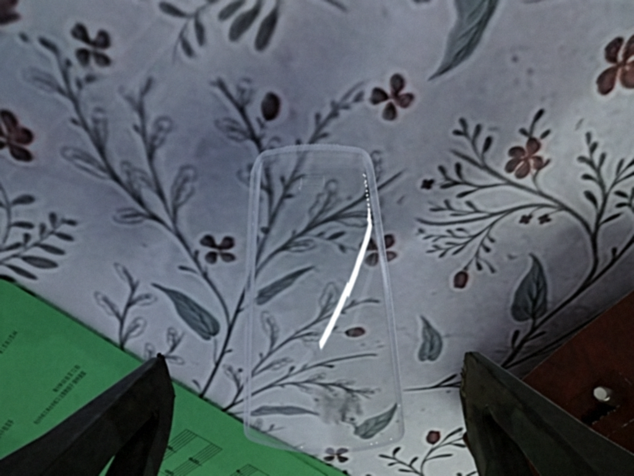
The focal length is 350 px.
pixel (77, 114) distance from viewpoint (centimeters)	11.5
nearer to lens (pixel (521, 469) / pixel (98, 57))	pixel (521, 469)
Euclidean distance pixel (98, 57) to pixel (77, 114) (centimeters)	2.0
pixel (371, 147) z-depth (centimeters)	11.7
